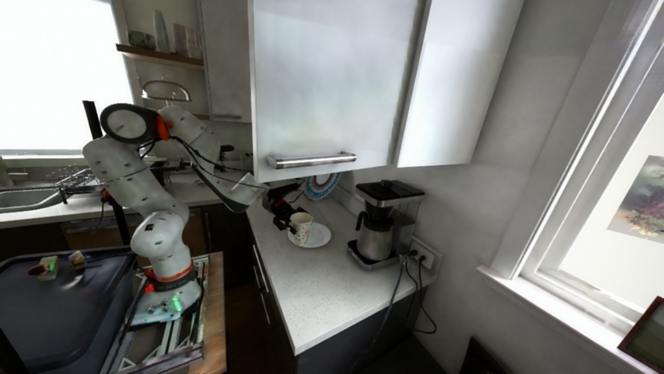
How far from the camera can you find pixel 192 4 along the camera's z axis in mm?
1443

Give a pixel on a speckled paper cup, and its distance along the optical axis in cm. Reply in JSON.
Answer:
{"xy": [301, 236], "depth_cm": 76.8}

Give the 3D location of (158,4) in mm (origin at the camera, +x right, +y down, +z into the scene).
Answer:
(-1192, -1250, 1364)

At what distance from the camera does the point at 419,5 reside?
1.409 feet

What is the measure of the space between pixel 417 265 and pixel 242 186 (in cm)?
83.9

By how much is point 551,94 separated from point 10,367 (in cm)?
134.7

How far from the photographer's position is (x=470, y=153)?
696mm

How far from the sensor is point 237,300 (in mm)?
1657

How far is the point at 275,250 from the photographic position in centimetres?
92.3

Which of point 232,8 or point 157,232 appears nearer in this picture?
point 157,232

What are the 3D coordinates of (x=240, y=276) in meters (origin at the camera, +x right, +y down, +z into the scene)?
(-0.773, 0.762, 1.685)

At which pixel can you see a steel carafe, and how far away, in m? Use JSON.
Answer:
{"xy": [371, 247], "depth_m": 0.842}

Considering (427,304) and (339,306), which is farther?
(427,304)

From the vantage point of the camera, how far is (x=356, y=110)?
1.336ft

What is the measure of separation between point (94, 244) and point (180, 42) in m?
1.379

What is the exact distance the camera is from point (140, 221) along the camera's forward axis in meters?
1.195

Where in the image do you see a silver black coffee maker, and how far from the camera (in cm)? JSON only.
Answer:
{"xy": [401, 243], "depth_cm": 89.3}

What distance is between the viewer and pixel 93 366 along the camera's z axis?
1.780 feet

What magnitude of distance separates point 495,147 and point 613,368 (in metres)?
0.616

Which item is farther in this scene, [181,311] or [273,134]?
[181,311]
